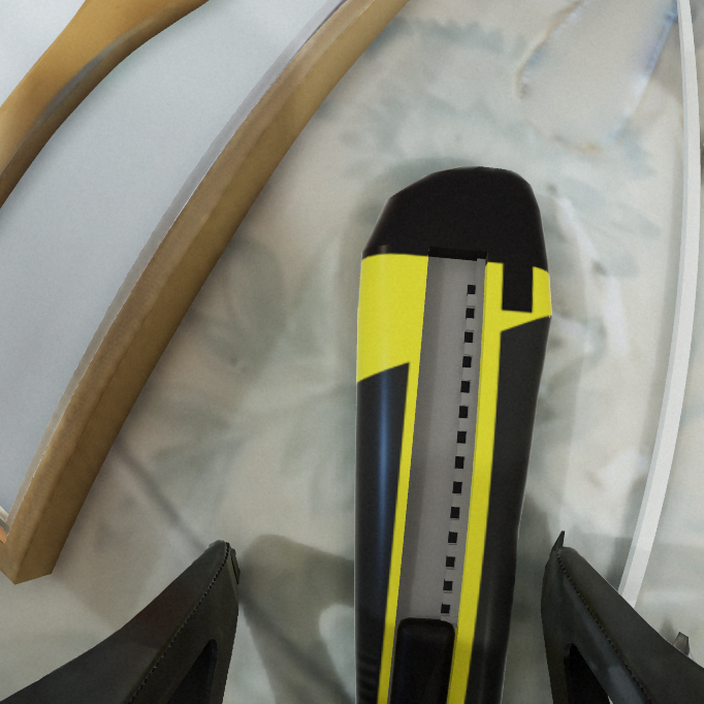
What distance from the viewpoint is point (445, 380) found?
3.68 inches

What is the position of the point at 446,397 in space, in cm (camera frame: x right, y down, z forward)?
(1.7, 0.8, 9.3)

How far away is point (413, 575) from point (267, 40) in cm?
12.8

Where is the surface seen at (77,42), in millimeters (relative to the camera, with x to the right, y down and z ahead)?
(-82, -84, 116)

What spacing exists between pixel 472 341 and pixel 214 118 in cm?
8.0

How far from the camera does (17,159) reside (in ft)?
0.363

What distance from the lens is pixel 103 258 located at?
10.9cm

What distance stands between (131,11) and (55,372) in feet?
0.328

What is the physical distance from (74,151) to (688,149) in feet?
0.529

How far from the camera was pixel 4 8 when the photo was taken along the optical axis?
0.432ft

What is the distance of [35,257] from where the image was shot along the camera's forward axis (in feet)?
0.363

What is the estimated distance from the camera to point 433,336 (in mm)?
95

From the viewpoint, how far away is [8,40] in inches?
5.02

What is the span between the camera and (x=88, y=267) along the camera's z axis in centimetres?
10.9

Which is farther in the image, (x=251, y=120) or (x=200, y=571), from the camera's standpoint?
(x=251, y=120)

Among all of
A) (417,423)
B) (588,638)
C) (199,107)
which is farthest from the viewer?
(199,107)

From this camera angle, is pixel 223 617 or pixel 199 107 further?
pixel 199 107

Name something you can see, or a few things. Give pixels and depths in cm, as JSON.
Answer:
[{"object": "wooden framed white board", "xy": [158, 309], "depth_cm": 10.2}]
